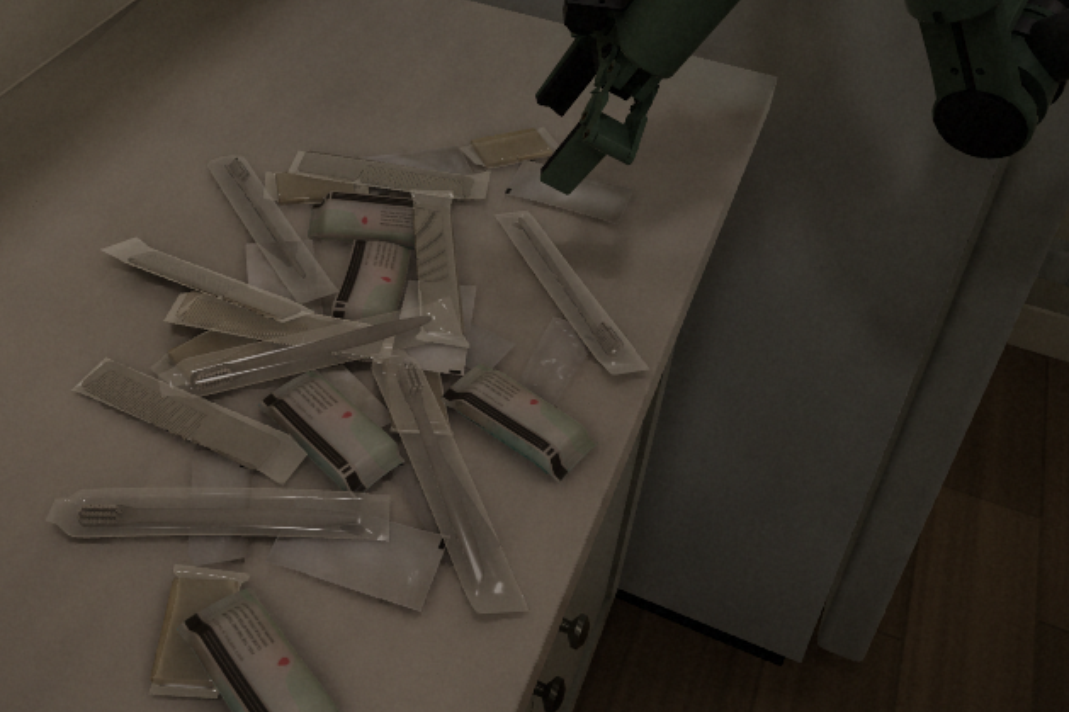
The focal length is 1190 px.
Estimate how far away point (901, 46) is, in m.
1.07
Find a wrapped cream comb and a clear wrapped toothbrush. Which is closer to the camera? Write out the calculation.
Wrapped cream comb: pixel (471, 187), depth ≈ 92.5 cm
Clear wrapped toothbrush: pixel (396, 328), depth ≈ 77.3 cm
Compare the depths: 77.3 < 92.5
Closer to the camera: clear wrapped toothbrush
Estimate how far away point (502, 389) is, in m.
0.75
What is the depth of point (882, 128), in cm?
111.8
